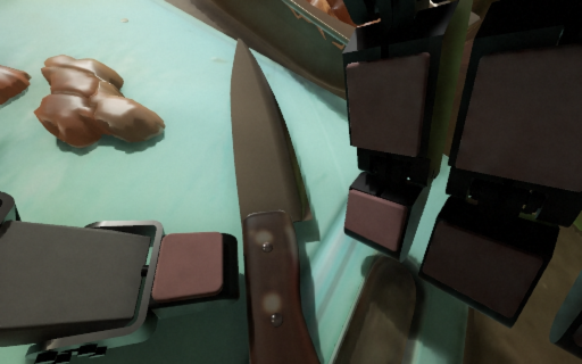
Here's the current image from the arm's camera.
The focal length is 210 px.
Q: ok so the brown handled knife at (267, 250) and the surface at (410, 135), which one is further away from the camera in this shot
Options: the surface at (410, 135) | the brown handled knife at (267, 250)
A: the brown handled knife at (267, 250)
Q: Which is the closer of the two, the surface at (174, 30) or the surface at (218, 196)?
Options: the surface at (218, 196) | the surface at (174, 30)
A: the surface at (218, 196)
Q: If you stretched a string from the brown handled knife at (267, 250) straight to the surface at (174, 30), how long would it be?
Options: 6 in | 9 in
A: 9 in
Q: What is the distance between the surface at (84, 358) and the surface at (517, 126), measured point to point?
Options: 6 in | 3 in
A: 6 in
